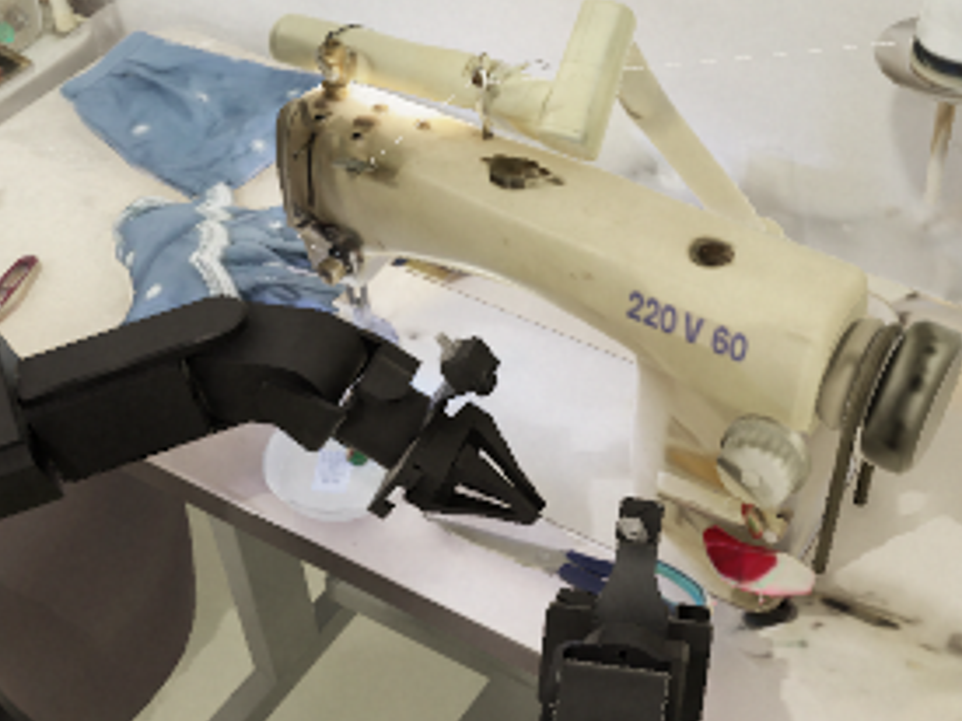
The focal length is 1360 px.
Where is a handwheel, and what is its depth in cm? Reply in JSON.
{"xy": [932, 379], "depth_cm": 80.9}
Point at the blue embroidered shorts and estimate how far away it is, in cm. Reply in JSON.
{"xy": [229, 131], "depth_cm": 126.6}
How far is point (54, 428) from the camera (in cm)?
86.3
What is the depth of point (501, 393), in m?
1.082
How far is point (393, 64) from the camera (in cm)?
94.1
